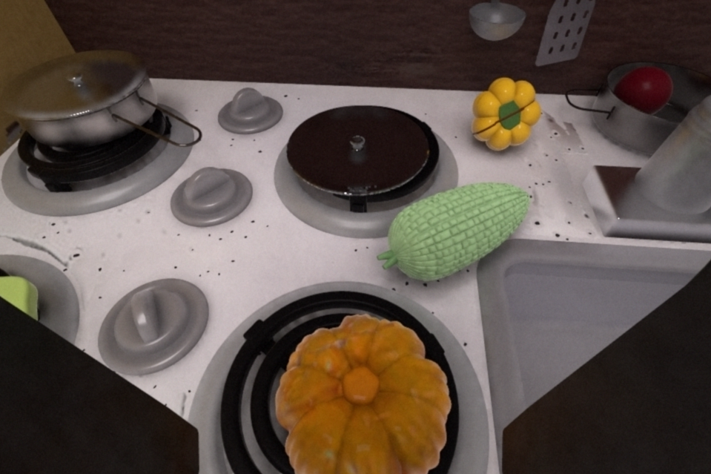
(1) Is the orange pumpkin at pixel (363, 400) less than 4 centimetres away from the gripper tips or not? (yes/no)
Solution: Yes.
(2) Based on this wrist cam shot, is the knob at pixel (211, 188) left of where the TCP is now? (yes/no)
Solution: Yes.
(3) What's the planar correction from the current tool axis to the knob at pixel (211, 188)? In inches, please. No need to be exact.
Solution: Shift 4 inches left and 3 inches up.
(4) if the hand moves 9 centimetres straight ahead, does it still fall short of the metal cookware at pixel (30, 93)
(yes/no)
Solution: Yes.
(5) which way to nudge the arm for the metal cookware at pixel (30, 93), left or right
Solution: Left.
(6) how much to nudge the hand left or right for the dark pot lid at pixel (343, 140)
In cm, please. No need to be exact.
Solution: Left by 1 centimetre.
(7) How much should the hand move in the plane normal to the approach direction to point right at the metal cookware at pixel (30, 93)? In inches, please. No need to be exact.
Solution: Move the gripper 9 inches left and 6 inches up.
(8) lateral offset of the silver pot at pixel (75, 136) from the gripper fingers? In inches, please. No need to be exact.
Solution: Left by 7 inches.
